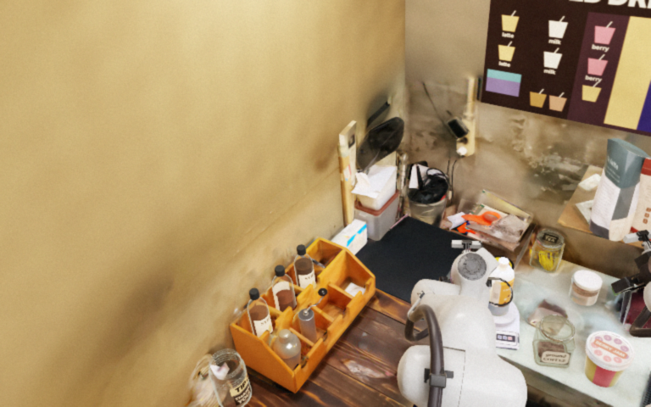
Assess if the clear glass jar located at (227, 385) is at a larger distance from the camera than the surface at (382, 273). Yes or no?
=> no
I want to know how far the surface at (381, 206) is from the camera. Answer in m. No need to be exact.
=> 2.1 metres
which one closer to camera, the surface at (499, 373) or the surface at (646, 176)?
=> the surface at (499, 373)
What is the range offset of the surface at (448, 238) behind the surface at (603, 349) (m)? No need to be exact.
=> 0.5 metres
